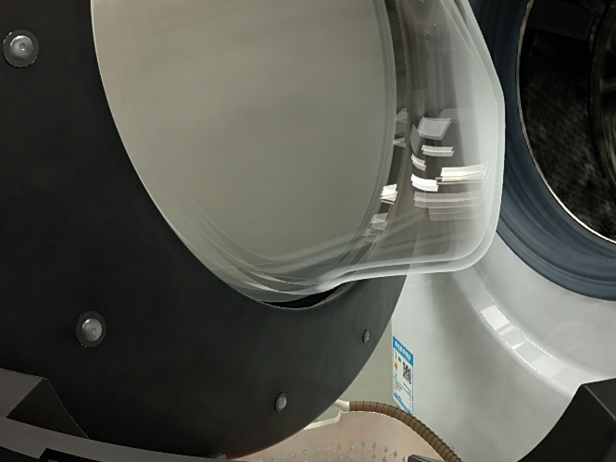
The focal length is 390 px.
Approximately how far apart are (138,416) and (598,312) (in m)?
0.276

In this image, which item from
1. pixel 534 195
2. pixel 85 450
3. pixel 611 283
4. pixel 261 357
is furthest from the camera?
pixel 534 195

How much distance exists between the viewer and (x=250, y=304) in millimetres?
157

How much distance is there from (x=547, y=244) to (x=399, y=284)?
0.132 meters

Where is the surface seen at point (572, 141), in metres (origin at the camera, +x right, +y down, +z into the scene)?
(0.397, -0.143, 0.488)

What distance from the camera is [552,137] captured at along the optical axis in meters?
0.479

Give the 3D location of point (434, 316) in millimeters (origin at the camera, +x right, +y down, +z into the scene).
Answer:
(142, 94, 415)

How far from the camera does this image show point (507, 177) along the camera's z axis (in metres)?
0.337

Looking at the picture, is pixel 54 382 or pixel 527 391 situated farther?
pixel 527 391

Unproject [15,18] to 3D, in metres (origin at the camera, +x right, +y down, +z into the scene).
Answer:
(-0.071, -0.053, 0.067)

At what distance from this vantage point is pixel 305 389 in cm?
20.0

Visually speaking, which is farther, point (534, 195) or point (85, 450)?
point (534, 195)

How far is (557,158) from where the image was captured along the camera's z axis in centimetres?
47.6

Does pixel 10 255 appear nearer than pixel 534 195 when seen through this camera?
Yes

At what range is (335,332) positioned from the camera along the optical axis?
22.7cm

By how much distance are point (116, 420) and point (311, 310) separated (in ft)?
0.392

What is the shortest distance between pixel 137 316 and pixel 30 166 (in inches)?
2.14

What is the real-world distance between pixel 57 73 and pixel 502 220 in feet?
1.080

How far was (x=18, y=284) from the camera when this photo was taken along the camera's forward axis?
77 mm

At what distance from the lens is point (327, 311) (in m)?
0.216

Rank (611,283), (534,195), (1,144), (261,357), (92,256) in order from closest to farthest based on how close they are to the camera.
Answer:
(1,144)
(92,256)
(261,357)
(611,283)
(534,195)

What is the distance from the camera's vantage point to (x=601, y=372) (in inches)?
8.18
